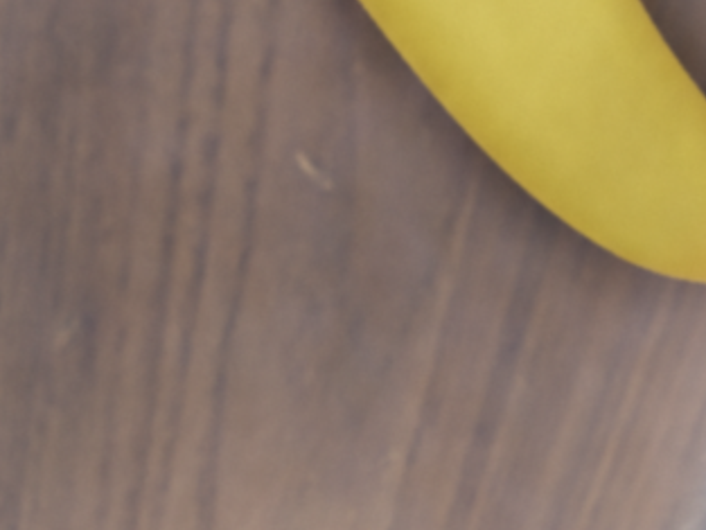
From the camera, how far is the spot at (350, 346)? The depth is 26.9 cm.
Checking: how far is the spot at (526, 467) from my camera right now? 29.4 cm from the camera.
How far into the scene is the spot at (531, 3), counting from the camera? 18.8 cm or so.
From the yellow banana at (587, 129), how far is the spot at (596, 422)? Just about 9.9 cm.
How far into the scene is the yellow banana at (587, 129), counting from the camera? Estimated at 20.5 cm.
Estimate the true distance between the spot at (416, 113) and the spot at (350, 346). I'd say 4.8 cm.
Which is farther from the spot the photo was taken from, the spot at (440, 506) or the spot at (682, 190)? That's the spot at (440, 506).
